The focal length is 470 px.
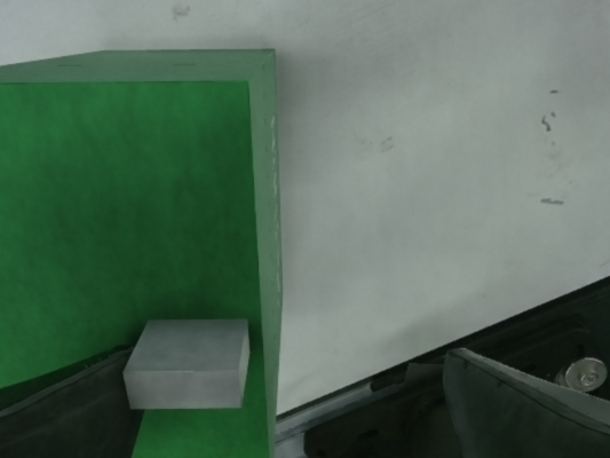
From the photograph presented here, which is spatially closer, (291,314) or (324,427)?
(291,314)

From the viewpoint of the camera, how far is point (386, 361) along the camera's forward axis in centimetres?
31.2

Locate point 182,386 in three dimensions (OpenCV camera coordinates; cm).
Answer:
(-3.0, 3.9, 11.5)

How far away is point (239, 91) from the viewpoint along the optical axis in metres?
0.109

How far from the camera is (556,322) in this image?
301mm

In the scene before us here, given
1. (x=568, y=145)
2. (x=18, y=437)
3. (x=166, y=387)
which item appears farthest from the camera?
(x=568, y=145)

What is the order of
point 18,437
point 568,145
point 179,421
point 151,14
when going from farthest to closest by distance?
point 568,145
point 151,14
point 179,421
point 18,437

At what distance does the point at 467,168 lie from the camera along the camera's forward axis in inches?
10.26

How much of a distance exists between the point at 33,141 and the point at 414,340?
9.97 inches

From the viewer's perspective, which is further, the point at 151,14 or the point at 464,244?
the point at 464,244

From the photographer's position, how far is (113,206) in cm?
12.0

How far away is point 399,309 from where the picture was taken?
0.296 m

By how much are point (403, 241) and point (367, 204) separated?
0.104ft

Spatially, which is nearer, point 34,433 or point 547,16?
point 34,433

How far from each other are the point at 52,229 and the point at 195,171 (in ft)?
0.135

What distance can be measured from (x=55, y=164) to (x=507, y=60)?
8.42 inches

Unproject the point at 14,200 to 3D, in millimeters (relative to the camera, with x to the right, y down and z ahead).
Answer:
(-73, -7, 119)

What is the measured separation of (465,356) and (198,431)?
0.087 m

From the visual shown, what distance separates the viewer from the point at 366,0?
22.7 centimetres

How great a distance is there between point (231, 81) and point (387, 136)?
0.158m

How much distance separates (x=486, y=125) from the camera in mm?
251

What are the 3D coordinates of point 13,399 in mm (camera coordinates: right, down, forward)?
(-51, 30, 82)

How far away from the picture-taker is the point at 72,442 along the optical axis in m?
0.092
